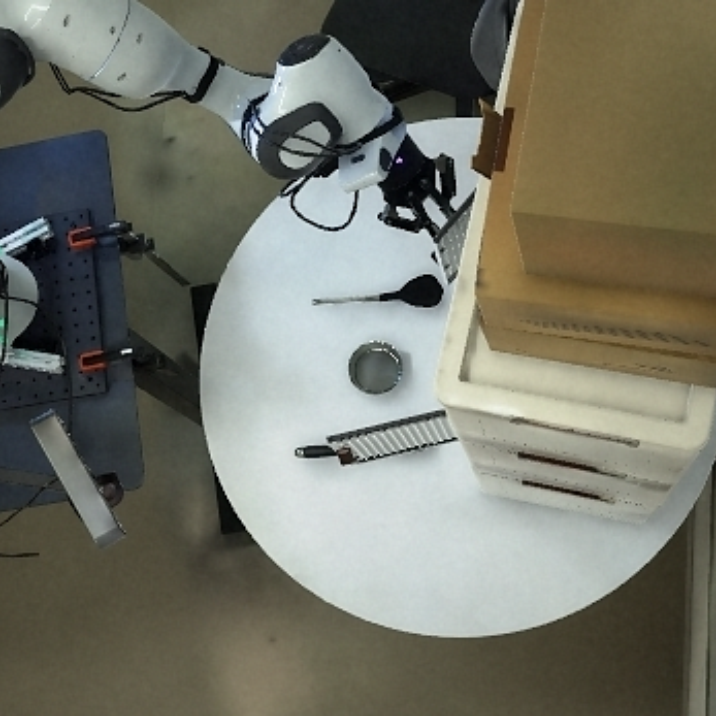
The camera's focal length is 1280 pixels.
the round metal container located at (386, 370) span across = 0.09 m
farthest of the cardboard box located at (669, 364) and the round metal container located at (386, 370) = the round metal container
